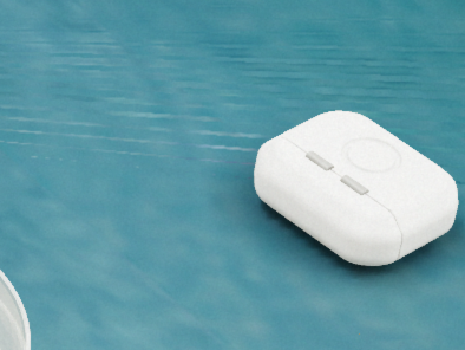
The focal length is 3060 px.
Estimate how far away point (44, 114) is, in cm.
94.1
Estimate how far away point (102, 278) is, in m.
0.883
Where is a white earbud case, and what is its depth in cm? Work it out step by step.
Position in the image: (360, 222)
Endpoints: (280, 134), (431, 241)
Span in the image = sqrt((431 - 280)^2 + (241 - 134)^2) = 185 px
True span: about 5.5 cm
Depth = focal length * true span / span in the image = 3060 * 5.5 / 185 = 91.0 cm
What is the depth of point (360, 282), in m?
0.891
